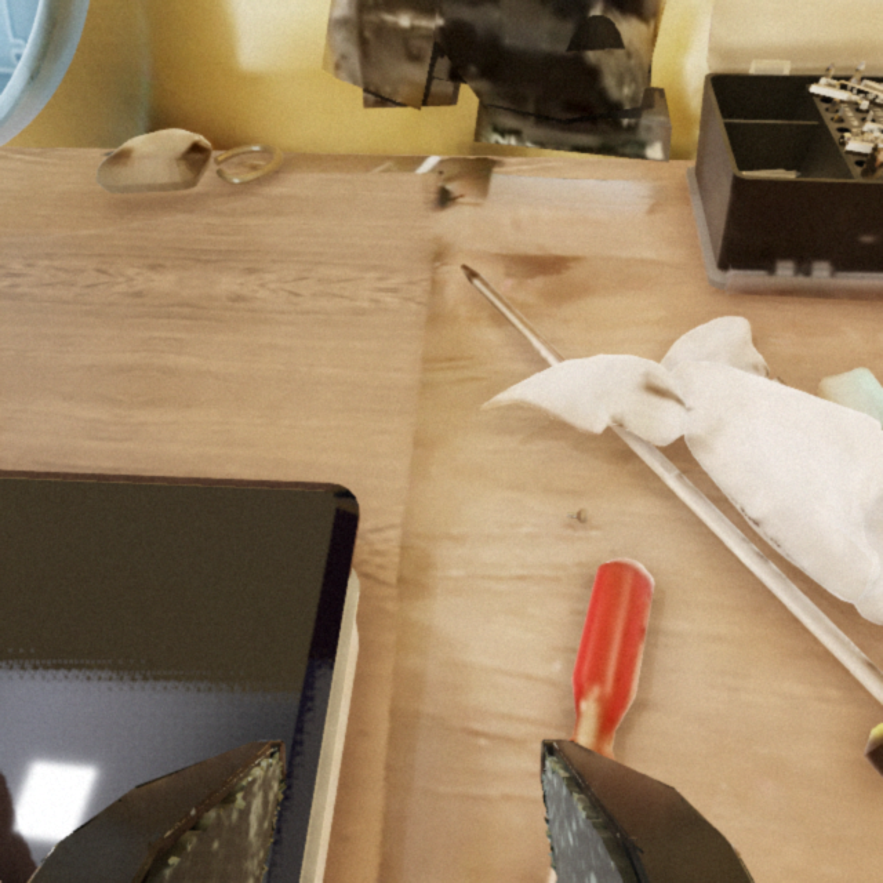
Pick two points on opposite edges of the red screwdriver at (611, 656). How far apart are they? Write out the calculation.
True span: about 1.5 cm
Edge pixels: (578, 649), (641, 663)
Span in the image = sqrt((641 - 578)^2 + (663 - 649)^2) = 65 px
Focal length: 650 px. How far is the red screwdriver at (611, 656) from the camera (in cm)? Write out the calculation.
Depth = focal length * true span / span in the image = 650 * 1.5 / 65 = 15.0 cm
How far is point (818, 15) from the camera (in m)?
0.266
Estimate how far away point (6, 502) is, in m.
0.162
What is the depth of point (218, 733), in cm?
12.9
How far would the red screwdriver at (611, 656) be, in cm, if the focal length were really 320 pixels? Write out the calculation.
Depth = focal length * true span / span in the image = 320 * 1.5 / 65 = 7.4 cm
